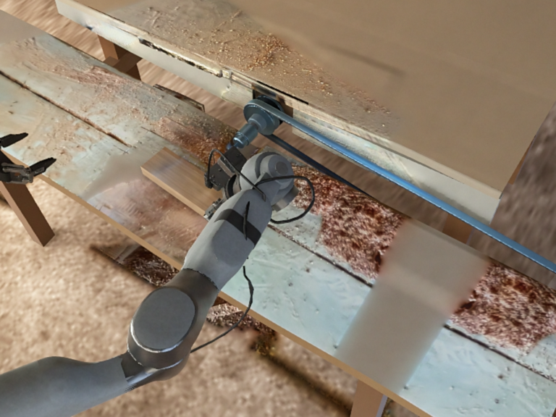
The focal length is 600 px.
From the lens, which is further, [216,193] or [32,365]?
[216,193]

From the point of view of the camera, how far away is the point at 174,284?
87.0 centimetres

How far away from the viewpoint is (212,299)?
910 millimetres

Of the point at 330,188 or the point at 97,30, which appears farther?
the point at 97,30

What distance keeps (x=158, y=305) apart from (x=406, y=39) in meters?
1.054

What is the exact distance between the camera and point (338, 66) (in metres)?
1.498

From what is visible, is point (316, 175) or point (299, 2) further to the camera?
point (299, 2)

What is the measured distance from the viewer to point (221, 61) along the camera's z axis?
1.535 meters

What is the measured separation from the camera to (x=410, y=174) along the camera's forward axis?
53.97 inches

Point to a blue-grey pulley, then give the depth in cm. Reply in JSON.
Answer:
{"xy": [266, 119], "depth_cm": 148.5}

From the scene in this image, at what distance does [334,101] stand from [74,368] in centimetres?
87.5

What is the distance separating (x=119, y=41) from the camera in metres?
1.739

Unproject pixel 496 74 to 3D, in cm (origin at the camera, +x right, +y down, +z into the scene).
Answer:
(53.7, -32.7, 147.0)

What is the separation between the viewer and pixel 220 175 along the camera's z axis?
1.221 meters

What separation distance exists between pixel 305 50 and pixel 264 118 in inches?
8.77

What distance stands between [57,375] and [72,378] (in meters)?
0.019

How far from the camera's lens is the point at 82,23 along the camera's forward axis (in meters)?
1.802

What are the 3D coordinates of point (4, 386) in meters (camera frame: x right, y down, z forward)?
(-0.349, 0.227, 0.765)
